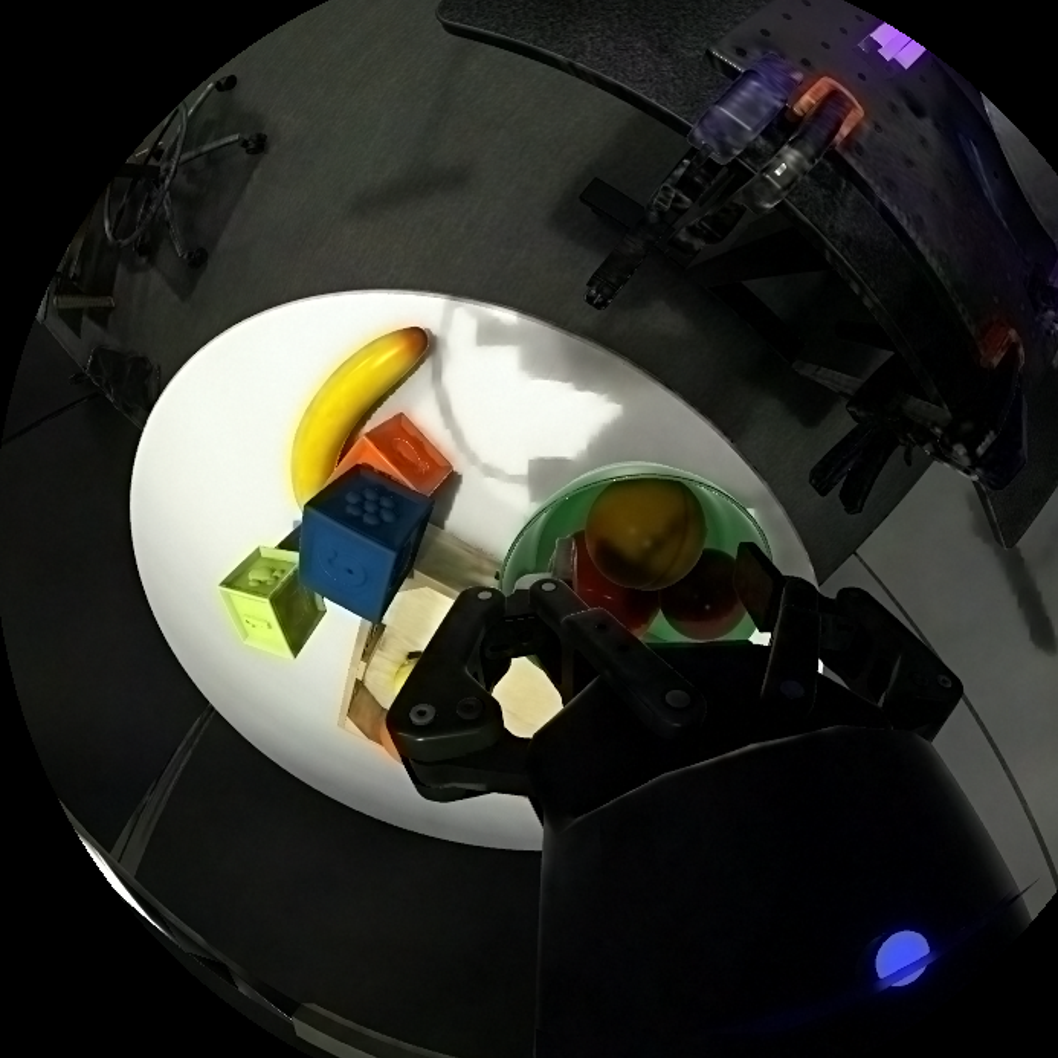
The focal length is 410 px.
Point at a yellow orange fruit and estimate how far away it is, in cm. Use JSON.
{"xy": [634, 513], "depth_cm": 17.6}
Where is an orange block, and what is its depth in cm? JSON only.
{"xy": [391, 437], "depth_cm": 22.6}
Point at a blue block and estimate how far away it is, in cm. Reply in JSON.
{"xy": [351, 536], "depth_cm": 16.7}
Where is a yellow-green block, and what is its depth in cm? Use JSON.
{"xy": [255, 591], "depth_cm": 20.1}
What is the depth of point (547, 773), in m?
0.064
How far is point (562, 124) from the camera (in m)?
0.595
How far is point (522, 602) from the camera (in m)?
0.121
